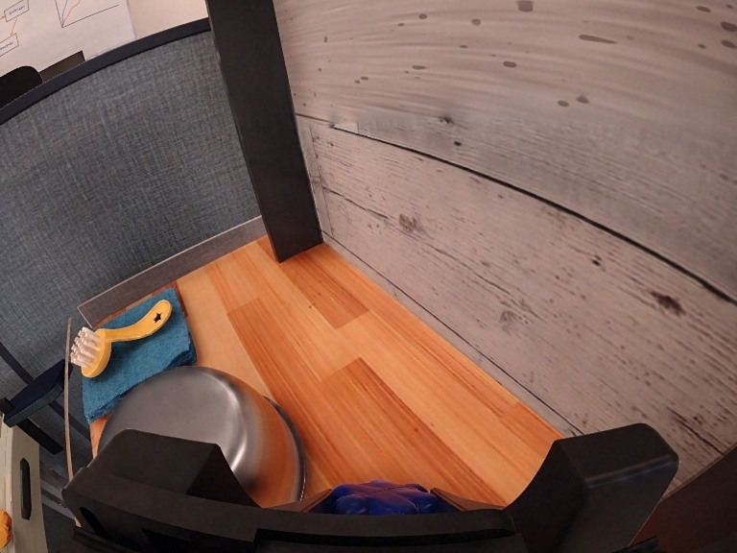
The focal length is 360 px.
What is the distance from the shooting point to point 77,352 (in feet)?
0.687

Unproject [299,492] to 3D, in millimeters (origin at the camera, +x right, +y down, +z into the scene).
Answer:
(-34, 108, 157)

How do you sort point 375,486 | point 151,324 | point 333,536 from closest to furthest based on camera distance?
1. point 333,536
2. point 375,486
3. point 151,324

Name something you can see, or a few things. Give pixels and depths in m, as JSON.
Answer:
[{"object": "yellow brush", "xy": [93, 365], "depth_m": 0.215}]

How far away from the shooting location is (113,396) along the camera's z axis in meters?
0.204

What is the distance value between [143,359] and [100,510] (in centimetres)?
24.4

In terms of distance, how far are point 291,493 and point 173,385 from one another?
80 mm

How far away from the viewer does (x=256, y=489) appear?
130 millimetres

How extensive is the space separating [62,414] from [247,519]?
20.03 inches

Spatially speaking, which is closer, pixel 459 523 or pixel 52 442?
pixel 459 523

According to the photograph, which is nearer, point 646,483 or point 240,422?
point 646,483

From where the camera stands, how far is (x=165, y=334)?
0.252 meters

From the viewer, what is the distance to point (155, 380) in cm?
16.5

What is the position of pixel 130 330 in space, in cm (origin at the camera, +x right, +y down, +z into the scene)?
(-19.3, 4.4, 25.0)

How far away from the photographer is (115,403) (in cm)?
20.7

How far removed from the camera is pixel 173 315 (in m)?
0.269

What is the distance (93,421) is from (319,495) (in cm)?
20.3

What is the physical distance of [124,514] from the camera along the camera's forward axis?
0.030 m
